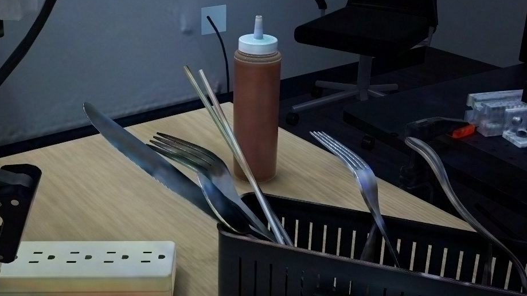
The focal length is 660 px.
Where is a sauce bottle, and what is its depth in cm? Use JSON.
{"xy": [264, 92], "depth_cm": 66.1}
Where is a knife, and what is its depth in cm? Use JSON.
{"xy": [132, 146], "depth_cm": 39.2}
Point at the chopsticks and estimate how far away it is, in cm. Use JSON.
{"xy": [273, 223], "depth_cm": 43.4}
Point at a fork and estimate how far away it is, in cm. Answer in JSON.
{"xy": [349, 158], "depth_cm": 43.1}
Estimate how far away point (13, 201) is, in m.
0.358
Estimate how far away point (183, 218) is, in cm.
62.9
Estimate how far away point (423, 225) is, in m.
0.422
